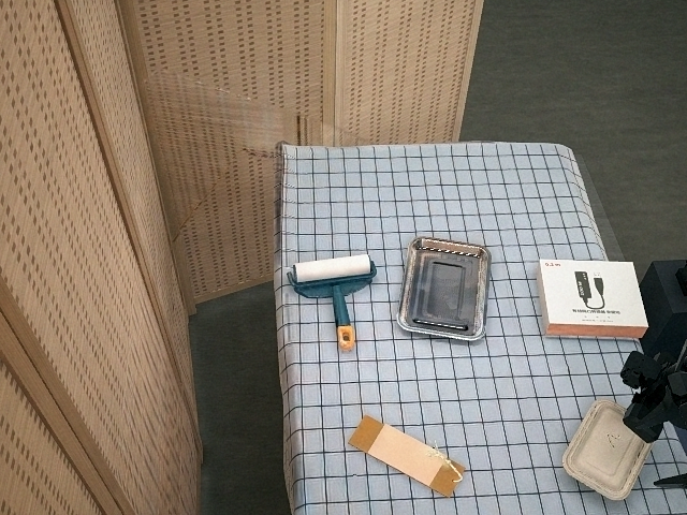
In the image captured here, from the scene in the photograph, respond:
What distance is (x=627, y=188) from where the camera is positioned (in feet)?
9.514

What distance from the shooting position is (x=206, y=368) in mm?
2394

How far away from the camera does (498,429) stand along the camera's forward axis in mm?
1479

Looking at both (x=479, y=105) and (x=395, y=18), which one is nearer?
(x=395, y=18)

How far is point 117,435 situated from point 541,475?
2.458 ft

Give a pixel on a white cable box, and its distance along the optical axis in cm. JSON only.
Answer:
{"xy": [614, 285], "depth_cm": 164.1}

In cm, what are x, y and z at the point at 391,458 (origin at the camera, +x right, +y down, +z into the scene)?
(8.7, 36.8, 143.3)

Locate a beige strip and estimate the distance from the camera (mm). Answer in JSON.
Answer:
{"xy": [409, 450], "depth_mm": 1444}

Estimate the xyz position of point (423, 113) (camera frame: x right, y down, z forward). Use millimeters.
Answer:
(241, -436, 2363)

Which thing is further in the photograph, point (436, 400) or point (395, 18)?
point (395, 18)

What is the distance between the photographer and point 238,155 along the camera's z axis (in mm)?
2097

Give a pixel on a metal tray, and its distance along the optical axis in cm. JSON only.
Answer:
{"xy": [442, 305], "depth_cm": 165.1}

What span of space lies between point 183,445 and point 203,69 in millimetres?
890

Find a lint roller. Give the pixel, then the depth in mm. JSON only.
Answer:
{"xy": [321, 285], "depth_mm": 1656}

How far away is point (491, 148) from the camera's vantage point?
76.54 inches

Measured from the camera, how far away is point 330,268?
5.428 ft

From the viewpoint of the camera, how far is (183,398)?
1905 mm

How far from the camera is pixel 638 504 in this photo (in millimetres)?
1394

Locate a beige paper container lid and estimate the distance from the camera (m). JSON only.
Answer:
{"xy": [609, 447], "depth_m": 1.410}

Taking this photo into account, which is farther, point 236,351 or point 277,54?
point 236,351

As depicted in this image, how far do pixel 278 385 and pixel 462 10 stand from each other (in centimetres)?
120.7

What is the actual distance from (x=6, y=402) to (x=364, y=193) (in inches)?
45.46
